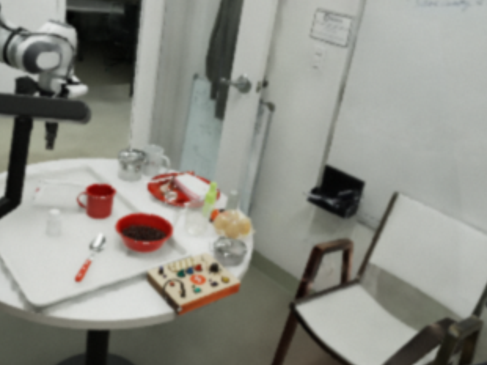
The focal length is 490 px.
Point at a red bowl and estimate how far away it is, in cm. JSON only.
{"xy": [140, 217], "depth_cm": 144.9}
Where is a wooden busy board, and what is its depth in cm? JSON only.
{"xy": [201, 277], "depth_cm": 125.8}
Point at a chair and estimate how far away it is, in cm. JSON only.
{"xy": [351, 326], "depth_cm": 173.8}
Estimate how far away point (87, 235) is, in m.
1.401
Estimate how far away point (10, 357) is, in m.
1.870
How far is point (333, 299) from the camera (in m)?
1.831
